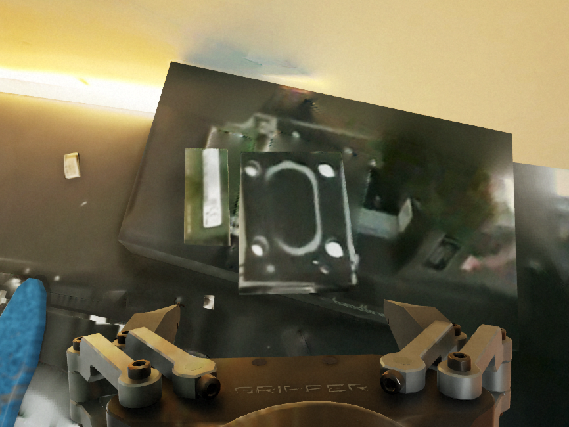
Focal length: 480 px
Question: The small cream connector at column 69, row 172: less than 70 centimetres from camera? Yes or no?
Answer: yes

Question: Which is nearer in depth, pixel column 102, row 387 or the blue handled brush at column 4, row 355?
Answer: pixel column 102, row 387

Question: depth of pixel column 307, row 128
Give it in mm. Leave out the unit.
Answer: 322

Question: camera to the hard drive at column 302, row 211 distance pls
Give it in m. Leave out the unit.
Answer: 0.299

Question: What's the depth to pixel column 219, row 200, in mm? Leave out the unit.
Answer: 303

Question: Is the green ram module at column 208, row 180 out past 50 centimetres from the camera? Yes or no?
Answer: no

